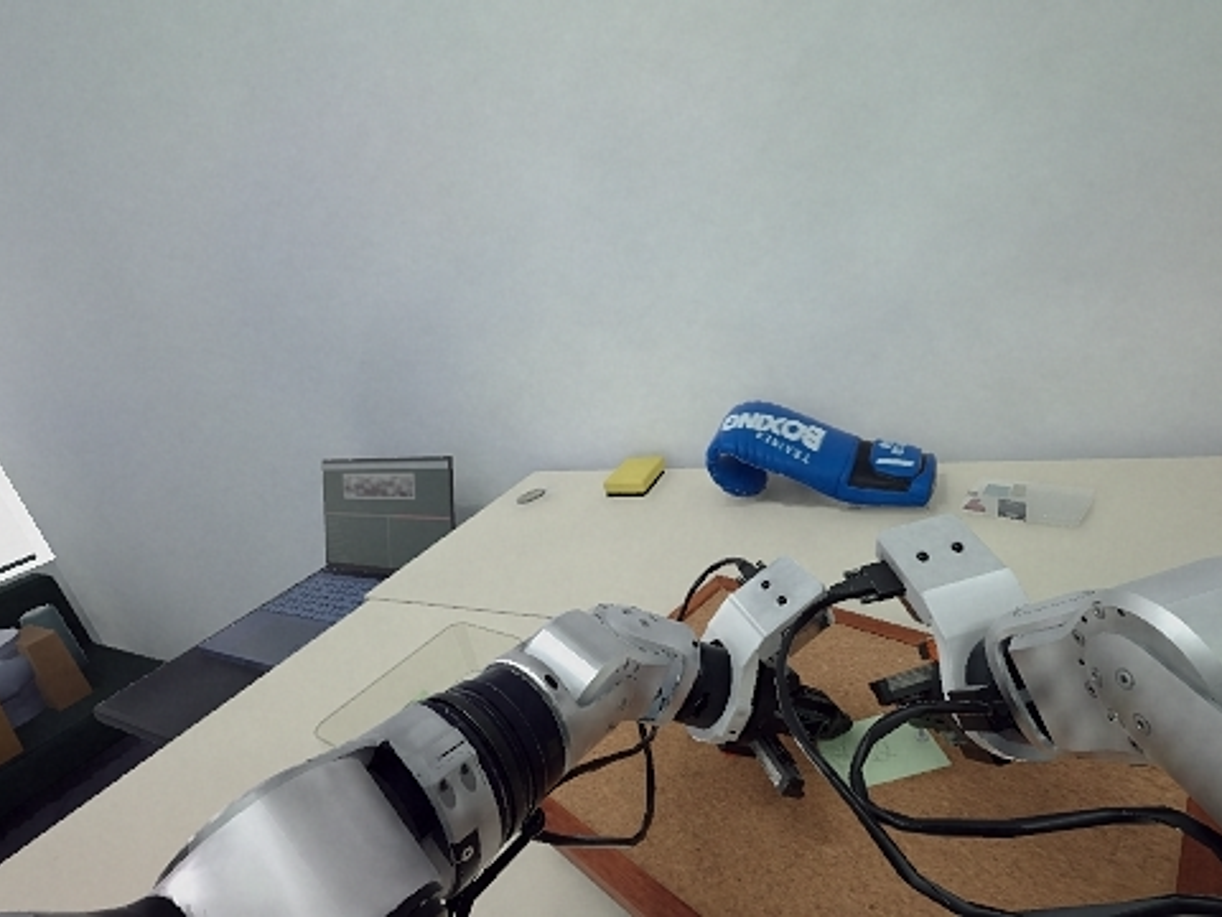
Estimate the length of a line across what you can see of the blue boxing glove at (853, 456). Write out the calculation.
True size ~ 27.1 cm
Opposite edges: (710, 445), (936, 463)
Size in pixels = sqrt((936 - 710)**2 + (463 - 445)**2) = 227 px
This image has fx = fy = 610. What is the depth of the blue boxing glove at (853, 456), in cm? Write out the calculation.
Depth = focal length * true size / size in pixels = 610 * 27.1 / 227 = 72.8 cm
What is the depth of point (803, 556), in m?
0.670
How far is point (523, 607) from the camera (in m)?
0.691
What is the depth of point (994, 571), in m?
0.304
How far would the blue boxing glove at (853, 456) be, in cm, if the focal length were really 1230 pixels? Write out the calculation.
Depth = focal length * true size / size in pixels = 1230 * 27.1 / 227 = 146.8 cm
